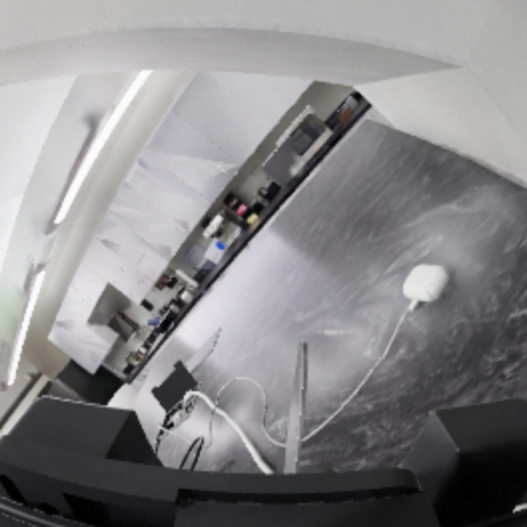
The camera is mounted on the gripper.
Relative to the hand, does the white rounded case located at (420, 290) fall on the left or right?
Right
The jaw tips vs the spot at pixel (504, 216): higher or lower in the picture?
Lower
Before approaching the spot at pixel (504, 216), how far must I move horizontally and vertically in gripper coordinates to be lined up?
Right 9.7 inches, up 2.9 inches
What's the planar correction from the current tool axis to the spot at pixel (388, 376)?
Right 4.4 inches, down 3.4 inches
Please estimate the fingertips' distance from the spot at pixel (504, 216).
13.5 inches
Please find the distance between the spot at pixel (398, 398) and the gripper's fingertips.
8.2 inches
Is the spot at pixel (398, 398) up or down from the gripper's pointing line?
Down
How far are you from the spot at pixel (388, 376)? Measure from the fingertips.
9.2 inches
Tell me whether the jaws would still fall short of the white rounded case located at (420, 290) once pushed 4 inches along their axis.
Yep
